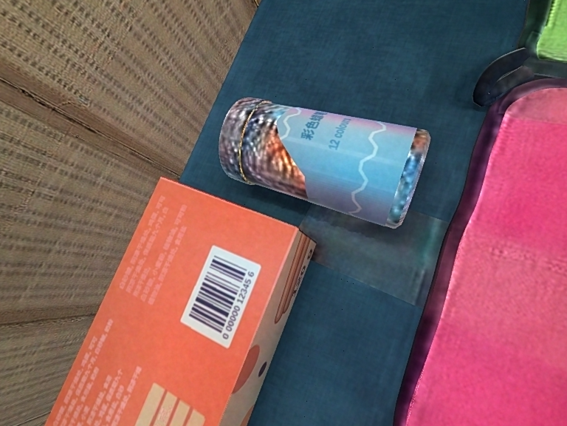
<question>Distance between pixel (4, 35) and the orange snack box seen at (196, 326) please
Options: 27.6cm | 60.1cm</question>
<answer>60.1cm</answer>
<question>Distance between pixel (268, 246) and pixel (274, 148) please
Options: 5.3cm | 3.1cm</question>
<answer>5.3cm</answer>
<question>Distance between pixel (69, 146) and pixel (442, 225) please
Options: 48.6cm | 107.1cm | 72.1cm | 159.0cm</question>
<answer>72.1cm</answer>
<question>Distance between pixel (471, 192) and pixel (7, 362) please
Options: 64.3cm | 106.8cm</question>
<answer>106.8cm</answer>
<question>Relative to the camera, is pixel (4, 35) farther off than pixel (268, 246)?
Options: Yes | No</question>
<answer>Yes</answer>
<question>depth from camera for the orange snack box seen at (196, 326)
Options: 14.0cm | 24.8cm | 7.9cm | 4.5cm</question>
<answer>14.0cm</answer>
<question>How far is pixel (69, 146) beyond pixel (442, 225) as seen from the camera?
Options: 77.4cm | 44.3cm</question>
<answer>44.3cm</answer>
